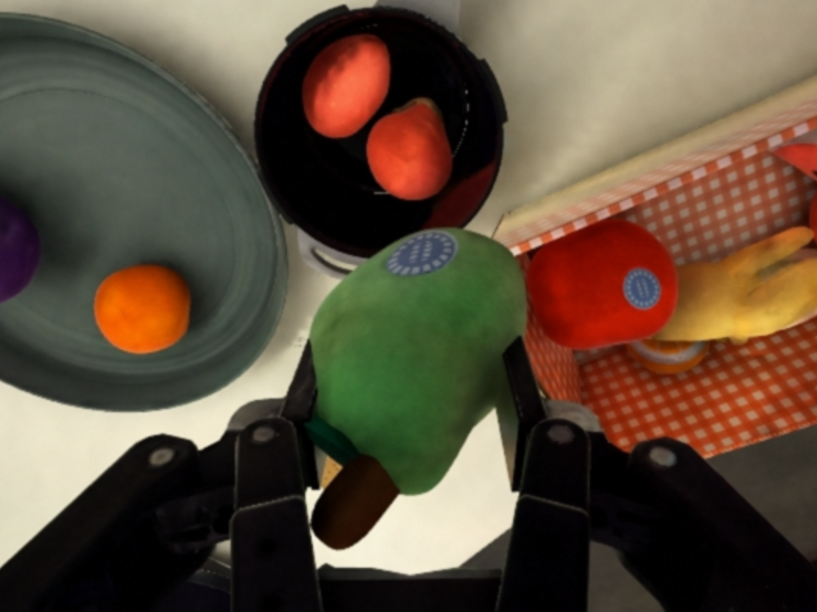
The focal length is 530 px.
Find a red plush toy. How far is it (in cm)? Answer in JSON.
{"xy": [607, 295], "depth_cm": 27.7}
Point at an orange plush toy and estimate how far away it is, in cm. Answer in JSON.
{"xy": [141, 319], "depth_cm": 31.5}
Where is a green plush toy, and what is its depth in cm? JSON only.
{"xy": [405, 394], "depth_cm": 11.1}
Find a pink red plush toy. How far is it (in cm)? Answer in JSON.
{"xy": [356, 95], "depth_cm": 25.8}
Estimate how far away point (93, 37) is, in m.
0.257
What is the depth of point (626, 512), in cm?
10.2
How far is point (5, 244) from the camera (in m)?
0.291
